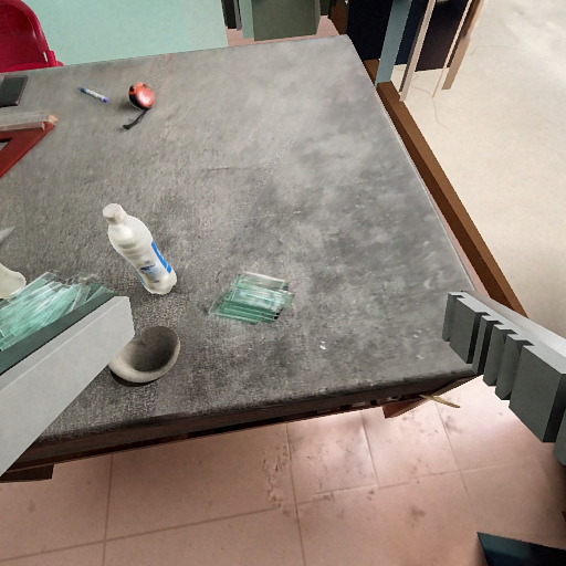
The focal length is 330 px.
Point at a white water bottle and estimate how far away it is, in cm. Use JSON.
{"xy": [163, 278], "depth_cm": 61.3}
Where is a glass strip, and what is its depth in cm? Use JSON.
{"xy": [34, 312], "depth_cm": 60.9}
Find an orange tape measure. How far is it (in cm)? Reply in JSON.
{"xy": [138, 91], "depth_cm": 90.2}
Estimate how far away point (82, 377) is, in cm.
6.2
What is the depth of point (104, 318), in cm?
7.0
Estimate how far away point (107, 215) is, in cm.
47.9
